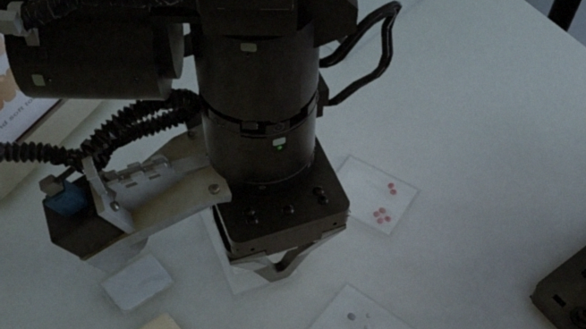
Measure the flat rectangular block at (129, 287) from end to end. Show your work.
Physical size: about 4.0 cm
Endpoints: (109, 301), (164, 265)
Size in pixels = sqrt((164 - 109)^2 + (301 - 265)^2) = 66 px
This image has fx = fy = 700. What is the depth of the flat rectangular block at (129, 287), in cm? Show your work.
Distance = focal length * physical size / size in pixels = 700 * 4.0 / 66 = 42.4 cm
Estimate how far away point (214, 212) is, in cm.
37.0
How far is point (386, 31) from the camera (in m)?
0.32
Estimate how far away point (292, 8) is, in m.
0.24
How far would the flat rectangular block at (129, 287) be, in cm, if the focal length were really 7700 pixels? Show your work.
Distance = focal length * physical size / size in pixels = 7700 * 4.0 / 66 = 466.7 cm
